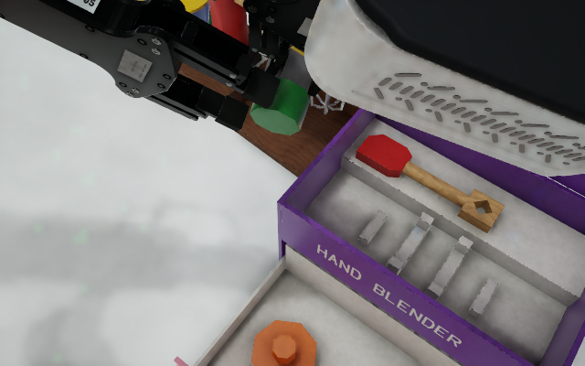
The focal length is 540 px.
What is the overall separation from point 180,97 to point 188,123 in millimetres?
252

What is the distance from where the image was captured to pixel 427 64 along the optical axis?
0.360 ft

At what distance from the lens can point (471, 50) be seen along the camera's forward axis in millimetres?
108

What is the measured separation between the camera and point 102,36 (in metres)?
0.275

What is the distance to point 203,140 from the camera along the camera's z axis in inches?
22.43

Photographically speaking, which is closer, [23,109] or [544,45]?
[544,45]

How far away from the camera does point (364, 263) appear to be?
373mm

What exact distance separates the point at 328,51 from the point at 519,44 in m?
0.041

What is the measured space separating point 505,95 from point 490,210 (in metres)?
0.325

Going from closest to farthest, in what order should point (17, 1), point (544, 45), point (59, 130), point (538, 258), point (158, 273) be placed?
point (544, 45) < point (17, 1) < point (538, 258) < point (158, 273) < point (59, 130)

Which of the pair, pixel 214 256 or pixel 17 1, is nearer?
pixel 17 1

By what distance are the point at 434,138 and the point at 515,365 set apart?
188mm

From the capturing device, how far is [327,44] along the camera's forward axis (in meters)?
0.122

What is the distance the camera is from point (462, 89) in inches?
4.63

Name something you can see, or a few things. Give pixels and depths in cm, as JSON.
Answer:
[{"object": "spatula", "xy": [398, 163], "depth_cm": 43.8}, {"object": "whisk", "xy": [330, 105], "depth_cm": 52.2}]

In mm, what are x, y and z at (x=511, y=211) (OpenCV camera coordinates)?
(174, 23, 427)

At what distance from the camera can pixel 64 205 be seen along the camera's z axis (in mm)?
526

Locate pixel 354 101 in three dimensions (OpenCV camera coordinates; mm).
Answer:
(16, -21, 141)
